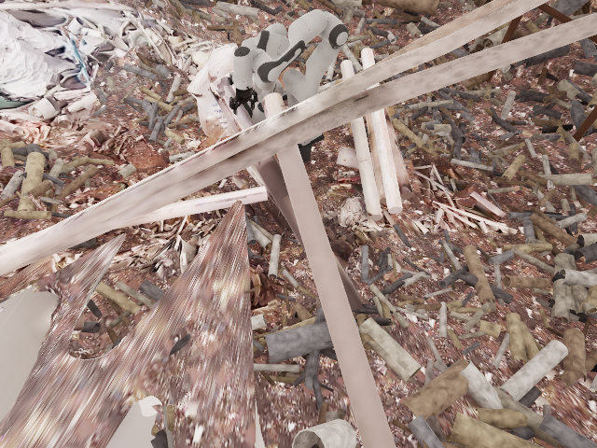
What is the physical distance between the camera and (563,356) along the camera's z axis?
1741 millimetres

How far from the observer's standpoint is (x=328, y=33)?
2043mm

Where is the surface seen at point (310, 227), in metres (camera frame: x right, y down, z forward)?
(0.050, 0.014, 1.859)

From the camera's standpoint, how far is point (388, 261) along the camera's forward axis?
2095 mm

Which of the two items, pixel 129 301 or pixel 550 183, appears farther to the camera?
pixel 550 183

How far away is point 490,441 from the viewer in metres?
1.534

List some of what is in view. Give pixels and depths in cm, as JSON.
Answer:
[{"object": "long pinkish-white pole", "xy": [390, 169], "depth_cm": 232.7}, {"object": "long curved beam", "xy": [374, 76], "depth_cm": 198.7}]

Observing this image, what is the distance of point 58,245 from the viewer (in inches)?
70.16

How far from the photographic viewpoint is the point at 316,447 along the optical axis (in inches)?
54.82

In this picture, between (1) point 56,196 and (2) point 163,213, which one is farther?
(1) point 56,196

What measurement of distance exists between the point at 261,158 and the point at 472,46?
215.8cm

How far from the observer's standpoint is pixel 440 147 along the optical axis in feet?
9.029

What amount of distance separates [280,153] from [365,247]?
0.602 m

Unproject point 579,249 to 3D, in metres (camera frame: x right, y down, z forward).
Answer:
(1.392, 0.127, 2.152)

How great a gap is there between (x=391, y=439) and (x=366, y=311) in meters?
0.544

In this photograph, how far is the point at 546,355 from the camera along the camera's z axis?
68.18 inches

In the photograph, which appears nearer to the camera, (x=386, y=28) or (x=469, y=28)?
(x=469, y=28)

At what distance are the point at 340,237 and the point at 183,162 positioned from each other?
85.9cm
